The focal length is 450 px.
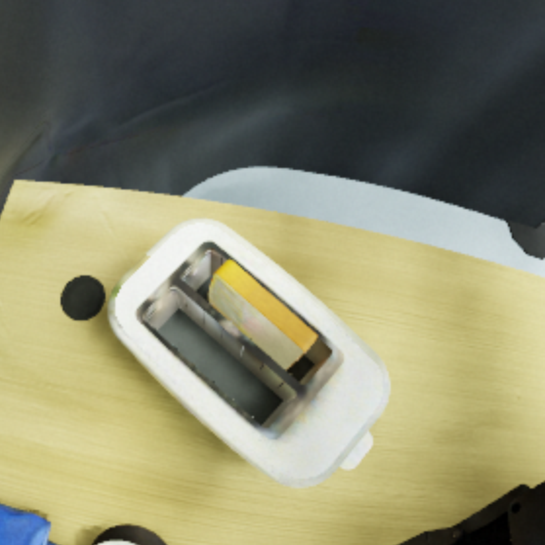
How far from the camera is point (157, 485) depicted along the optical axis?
43.1 centimetres

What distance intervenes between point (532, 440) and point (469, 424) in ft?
0.35

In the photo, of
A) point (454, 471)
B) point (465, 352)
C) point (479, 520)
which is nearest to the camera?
point (479, 520)

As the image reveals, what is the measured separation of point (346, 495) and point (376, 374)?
0.666ft

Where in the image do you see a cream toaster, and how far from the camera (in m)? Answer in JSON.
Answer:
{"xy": [317, 399], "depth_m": 0.324}

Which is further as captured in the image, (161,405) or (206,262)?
(161,405)

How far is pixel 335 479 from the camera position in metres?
0.46

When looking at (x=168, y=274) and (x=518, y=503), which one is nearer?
(x=518, y=503)

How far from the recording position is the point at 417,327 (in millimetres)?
531

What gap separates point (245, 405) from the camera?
0.37 m

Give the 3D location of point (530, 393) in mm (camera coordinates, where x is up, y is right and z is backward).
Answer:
(-149, 351, -519)

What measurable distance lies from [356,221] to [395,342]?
95.0 centimetres

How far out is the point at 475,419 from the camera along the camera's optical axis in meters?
0.50

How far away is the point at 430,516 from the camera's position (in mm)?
449

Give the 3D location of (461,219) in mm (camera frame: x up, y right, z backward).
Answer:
(201, 671, -1490)

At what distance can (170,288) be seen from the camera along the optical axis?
34.9 cm

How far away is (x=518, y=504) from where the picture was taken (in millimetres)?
143

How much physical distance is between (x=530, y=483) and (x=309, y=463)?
38.2 centimetres
